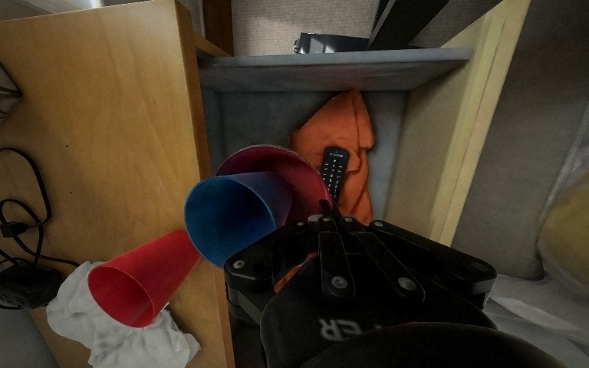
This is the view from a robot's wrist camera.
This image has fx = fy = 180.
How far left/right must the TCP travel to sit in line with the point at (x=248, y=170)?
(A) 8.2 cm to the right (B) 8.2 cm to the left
B
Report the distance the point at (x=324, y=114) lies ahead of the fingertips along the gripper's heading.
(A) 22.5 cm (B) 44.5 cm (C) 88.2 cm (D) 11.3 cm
A
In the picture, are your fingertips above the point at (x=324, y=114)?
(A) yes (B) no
B
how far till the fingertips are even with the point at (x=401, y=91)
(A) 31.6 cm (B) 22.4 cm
B
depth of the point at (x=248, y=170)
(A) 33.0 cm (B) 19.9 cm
B
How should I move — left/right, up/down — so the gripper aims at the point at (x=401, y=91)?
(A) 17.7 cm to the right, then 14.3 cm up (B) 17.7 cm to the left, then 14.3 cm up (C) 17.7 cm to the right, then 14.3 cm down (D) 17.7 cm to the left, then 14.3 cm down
A
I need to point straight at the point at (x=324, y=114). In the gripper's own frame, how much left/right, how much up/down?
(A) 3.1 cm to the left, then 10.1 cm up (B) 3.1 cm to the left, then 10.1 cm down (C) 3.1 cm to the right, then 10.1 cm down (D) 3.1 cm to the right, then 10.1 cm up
D
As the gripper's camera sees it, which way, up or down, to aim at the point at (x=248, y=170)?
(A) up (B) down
A
